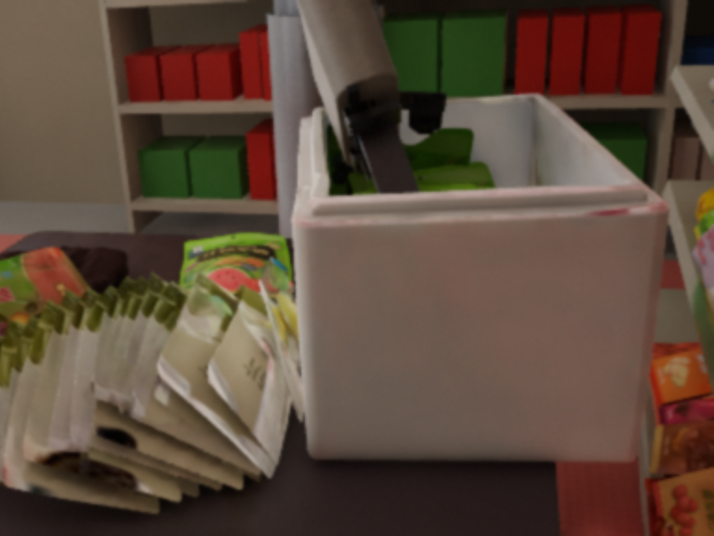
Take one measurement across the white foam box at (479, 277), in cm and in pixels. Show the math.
True size ~ 20.8 cm
Edges: (296, 277), (661, 277)
Size in the image = 661 - 296 = 365 px
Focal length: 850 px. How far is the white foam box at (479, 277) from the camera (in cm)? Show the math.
Distance from the camera = focal length * true size / size in the image = 850 * 20.8 / 365 = 48.4 cm
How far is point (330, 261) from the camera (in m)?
0.505
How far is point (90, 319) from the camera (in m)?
0.620
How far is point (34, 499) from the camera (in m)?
0.551
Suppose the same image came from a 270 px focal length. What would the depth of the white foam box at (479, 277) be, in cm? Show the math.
Distance from the camera = focal length * true size / size in the image = 270 * 20.8 / 365 = 15.4 cm
